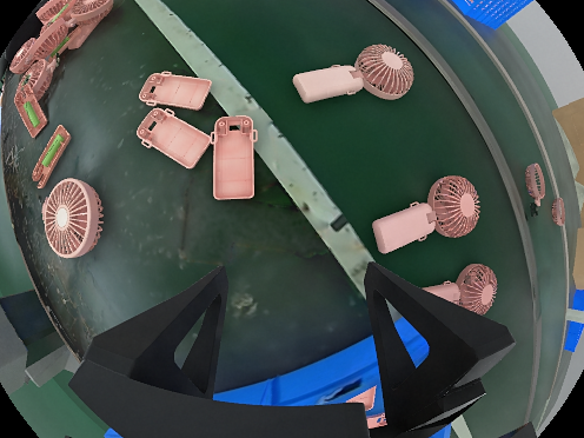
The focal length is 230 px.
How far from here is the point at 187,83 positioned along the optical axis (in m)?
0.23

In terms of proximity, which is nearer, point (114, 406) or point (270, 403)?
point (114, 406)

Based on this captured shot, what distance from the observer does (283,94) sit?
0.26 m

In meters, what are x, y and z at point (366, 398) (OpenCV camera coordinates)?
(0.107, 0.254, 0.241)

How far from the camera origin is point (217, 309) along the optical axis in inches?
3.86

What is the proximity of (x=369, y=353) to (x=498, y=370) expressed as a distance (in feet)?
1.74

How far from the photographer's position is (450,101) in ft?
1.03

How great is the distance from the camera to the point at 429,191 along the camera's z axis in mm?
290

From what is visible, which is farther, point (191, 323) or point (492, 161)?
point (492, 161)

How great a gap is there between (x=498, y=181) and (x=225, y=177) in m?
0.50

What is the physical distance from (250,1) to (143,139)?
0.31 m

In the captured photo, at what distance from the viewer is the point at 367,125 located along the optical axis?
0.916ft

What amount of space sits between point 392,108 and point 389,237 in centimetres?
19.1

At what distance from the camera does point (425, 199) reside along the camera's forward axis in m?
0.29

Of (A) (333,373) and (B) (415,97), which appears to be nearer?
(A) (333,373)

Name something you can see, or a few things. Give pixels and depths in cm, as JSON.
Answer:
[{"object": "pink fan", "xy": [393, 231], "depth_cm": 25.2}, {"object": "pink cover", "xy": [230, 172], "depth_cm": 23.4}]

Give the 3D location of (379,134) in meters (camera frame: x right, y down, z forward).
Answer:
(0.120, -0.115, 0.281)

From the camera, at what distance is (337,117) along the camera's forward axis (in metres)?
0.27
